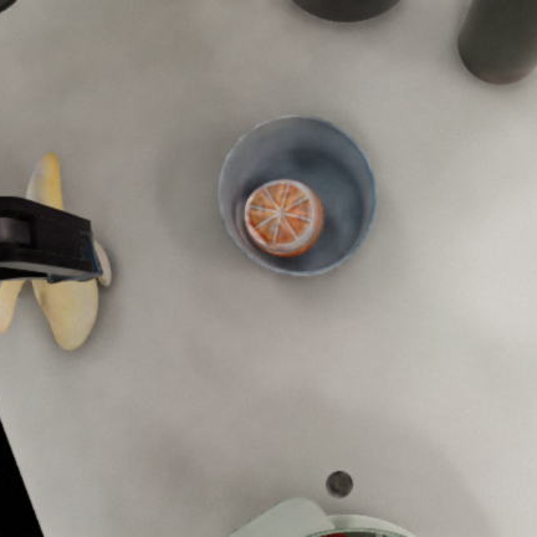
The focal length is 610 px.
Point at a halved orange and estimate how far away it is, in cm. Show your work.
Location: (291, 215)
Edges: (256, 189), (313, 246)
Apparent size = √((313 - 256)² + (246 - 189)²) = 81 px
True size ≈ 5.7 cm
Depth = focal length · true size / apparent size = 610 · 5.7 / 81 = 42.9 cm
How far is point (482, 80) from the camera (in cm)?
48.9
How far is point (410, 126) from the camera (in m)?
0.488
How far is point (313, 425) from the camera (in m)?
0.464
